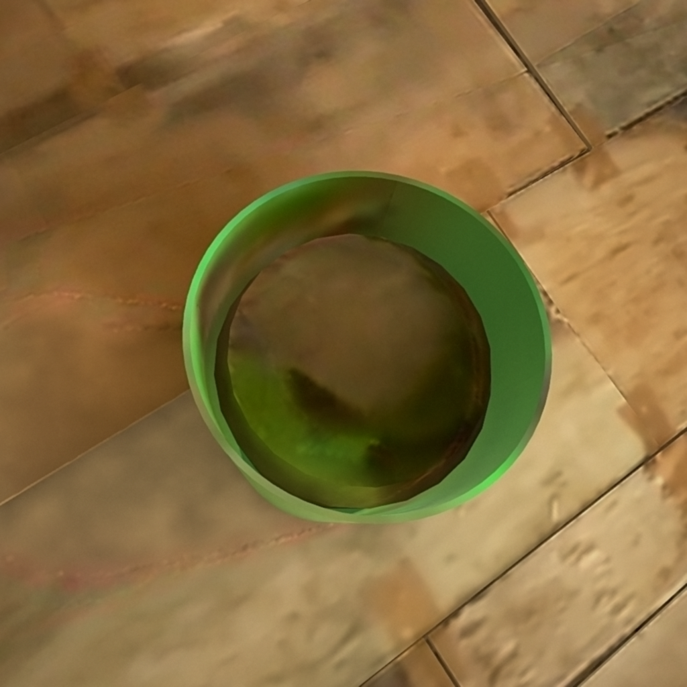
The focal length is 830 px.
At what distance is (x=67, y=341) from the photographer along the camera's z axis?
0.779 ft

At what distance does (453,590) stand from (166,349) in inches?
4.28

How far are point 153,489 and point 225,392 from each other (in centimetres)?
6.8

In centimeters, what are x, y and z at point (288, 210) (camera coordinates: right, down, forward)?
(-1.2, -3.0, 18.9)

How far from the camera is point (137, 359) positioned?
239 millimetres

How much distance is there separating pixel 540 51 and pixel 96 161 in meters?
0.165

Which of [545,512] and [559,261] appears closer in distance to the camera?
[545,512]

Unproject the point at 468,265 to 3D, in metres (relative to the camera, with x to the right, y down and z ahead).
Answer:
(0.030, -0.019, 0.198)

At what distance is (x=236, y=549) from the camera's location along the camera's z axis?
0.235 m

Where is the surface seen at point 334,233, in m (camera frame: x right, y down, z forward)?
(-0.002, -0.027, 0.204)

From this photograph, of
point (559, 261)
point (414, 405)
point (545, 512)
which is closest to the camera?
point (414, 405)

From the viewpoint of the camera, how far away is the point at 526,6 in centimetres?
31.2

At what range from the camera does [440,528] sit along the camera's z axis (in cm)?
24.5

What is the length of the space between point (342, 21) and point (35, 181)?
123 mm

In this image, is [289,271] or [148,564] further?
[148,564]

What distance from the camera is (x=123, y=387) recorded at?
0.235 m

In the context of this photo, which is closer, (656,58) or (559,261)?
(559,261)

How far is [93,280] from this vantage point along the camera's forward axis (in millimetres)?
245

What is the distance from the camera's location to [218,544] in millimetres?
235

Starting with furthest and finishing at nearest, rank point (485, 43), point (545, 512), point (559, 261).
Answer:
point (485, 43)
point (559, 261)
point (545, 512)

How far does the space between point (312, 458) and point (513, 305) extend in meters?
0.058

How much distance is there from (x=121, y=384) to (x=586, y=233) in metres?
0.164

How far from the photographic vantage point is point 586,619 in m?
0.243
